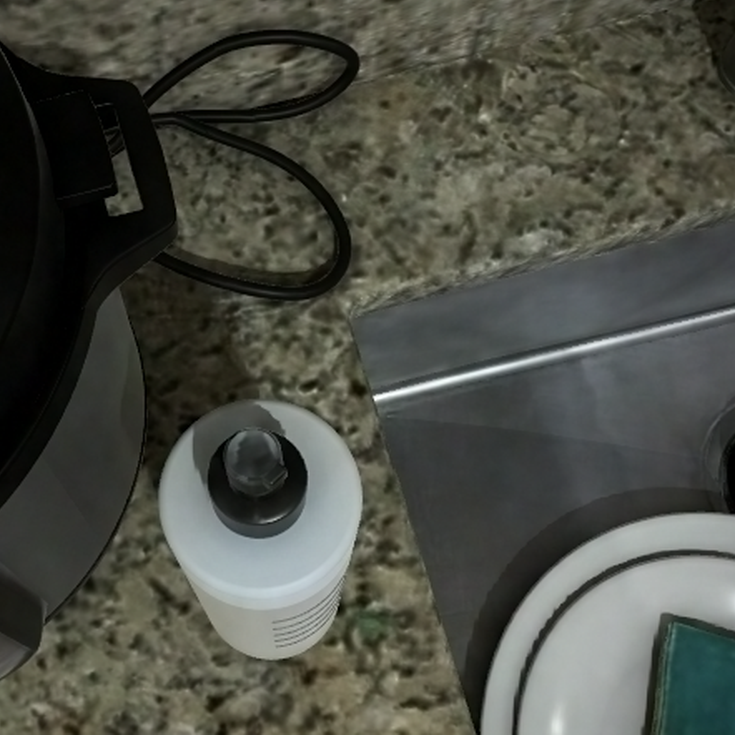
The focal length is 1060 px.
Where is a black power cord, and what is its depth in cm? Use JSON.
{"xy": [351, 57], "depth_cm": 52.5}
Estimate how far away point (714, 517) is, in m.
0.601
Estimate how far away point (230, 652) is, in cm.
46.5
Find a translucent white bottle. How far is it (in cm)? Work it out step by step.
Pixel: (290, 586)
Endpoints: (183, 568), (360, 479)
Apparent span = sqrt((360 - 183)^2 + (568 - 479)^2) = 198 px
Actual span: about 5.8 cm
Depth = focal length * actual span / apparent span = 1060 * 5.8 / 198 = 31.1 cm
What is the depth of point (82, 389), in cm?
33.5
